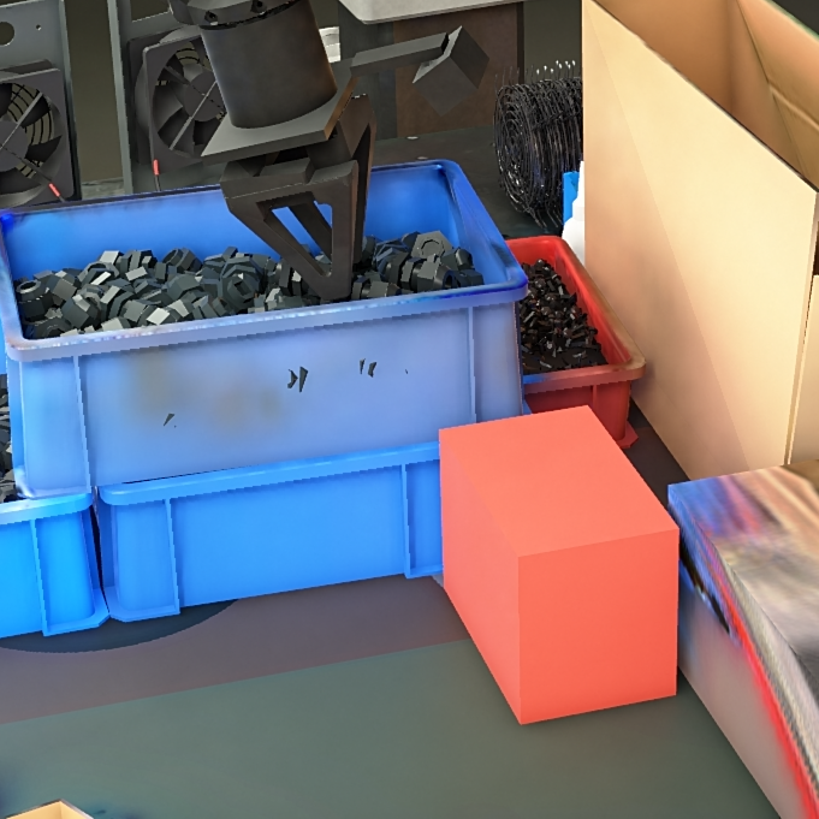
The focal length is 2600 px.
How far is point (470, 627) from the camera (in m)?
1.328
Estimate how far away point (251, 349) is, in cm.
131.4
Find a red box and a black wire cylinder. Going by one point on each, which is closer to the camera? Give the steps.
Red box: pixel (607, 580), depth ≈ 123.6 cm
Black wire cylinder: pixel (532, 172), depth ≈ 175.2 cm
Depths: 123.6 < 175.2
Closer: red box
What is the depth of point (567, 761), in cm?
123.2
